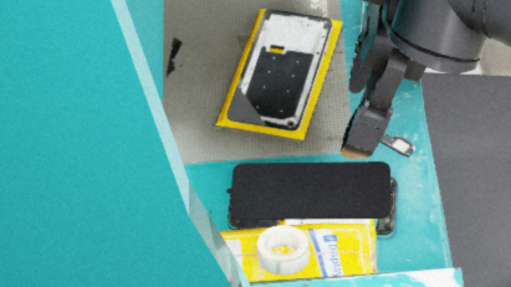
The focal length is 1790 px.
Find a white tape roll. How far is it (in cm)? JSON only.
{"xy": [274, 235], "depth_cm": 169.4}
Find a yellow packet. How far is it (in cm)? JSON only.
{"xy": [308, 108], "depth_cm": 185.6}
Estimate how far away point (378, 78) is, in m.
1.59
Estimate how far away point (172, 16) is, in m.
1.97
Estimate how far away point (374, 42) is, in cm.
155.1
